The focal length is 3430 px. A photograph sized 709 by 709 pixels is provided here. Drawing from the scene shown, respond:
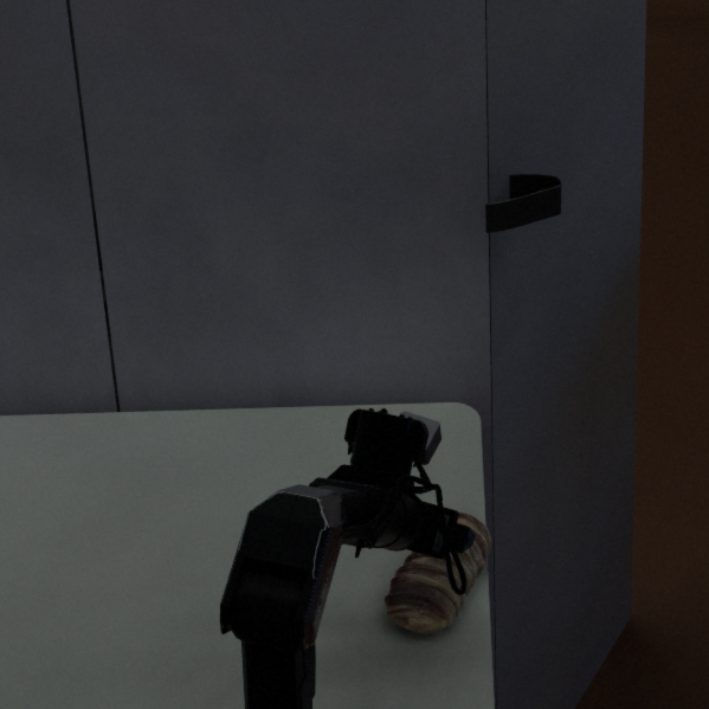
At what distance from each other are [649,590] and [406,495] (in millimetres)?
1262

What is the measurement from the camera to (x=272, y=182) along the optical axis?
3.461 metres

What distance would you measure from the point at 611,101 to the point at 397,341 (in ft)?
1.242

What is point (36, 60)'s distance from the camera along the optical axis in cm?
335.3

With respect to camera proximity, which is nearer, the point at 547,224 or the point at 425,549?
the point at 425,549

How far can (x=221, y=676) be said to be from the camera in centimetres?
340.1

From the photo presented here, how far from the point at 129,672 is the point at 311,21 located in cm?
67.0

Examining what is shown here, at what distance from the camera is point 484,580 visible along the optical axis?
3482 millimetres

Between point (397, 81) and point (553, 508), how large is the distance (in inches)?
31.12

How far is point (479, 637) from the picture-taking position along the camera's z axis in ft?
11.240

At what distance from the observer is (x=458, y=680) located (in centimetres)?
338.6

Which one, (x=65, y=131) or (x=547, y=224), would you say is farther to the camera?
(x=547, y=224)

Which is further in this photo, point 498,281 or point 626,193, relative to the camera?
point 626,193

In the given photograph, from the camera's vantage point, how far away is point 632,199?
154.46 inches

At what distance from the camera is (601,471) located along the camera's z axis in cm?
413.1

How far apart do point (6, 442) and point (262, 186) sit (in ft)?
1.401

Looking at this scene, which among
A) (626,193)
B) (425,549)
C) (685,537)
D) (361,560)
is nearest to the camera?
(425,549)

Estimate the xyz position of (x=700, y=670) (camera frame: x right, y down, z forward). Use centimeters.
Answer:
(44.1, 40.4, 438.3)

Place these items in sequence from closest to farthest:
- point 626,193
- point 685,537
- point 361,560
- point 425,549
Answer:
point 425,549 → point 361,560 → point 626,193 → point 685,537

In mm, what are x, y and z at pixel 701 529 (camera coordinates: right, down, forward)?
(461, 233, 4563)

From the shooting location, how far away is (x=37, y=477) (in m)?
3.613

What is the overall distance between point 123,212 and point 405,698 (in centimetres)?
57.3

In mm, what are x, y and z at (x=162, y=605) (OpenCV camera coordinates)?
(-194, 254, 3473)
